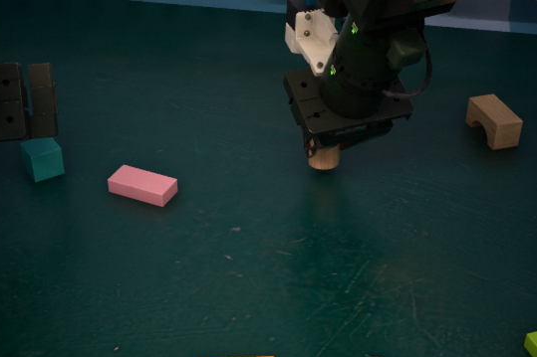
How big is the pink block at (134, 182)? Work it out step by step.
Real size ≈ 6.1 cm
Endpoints: (110, 176), (174, 194)
Size in pixels = √((174 - 110)² + (194 - 176)²) = 66 px
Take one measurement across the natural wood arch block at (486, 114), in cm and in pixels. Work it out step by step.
Real size ≈ 7.1 cm
Endpoints: (469, 97), (518, 146)
Size in pixels = √((518 - 469)² + (146 - 97)²) = 69 px
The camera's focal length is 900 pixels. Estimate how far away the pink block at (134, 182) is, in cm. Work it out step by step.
Distance = focal length · real size / size in pixels = 900 · 6.1 / 66 = 83.2 cm
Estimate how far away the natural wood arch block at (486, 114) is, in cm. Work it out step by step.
Distance = focal length · real size / size in pixels = 900 · 7.1 / 69 = 92.6 cm
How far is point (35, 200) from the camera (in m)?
0.823
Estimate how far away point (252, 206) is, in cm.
81.7
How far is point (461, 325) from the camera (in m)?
0.692
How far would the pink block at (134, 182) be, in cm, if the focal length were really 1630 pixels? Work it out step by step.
Distance = focal length · real size / size in pixels = 1630 · 6.1 / 66 = 150.7 cm
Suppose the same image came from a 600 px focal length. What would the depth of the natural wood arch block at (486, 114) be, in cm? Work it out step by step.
Distance = focal length · real size / size in pixels = 600 · 7.1 / 69 = 61.7 cm
